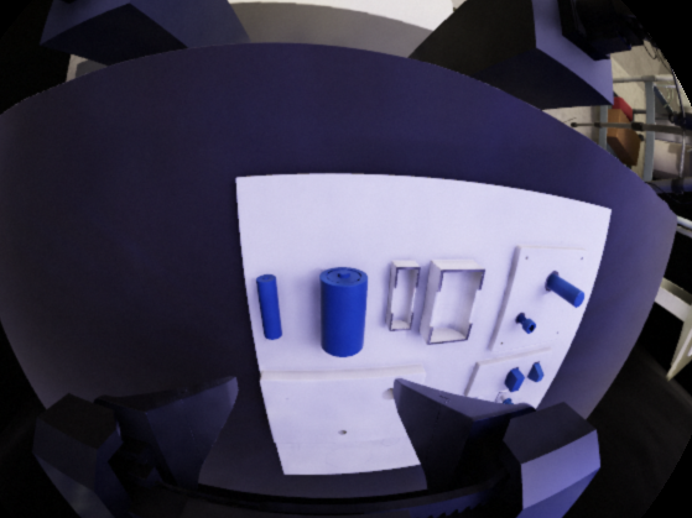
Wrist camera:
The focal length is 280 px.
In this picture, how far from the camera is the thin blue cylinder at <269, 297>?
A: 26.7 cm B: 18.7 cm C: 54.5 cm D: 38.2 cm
B: 18.7 cm

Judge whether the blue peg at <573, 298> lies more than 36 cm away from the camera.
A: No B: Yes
A: No

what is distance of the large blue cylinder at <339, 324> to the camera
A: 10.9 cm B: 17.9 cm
B: 17.9 cm

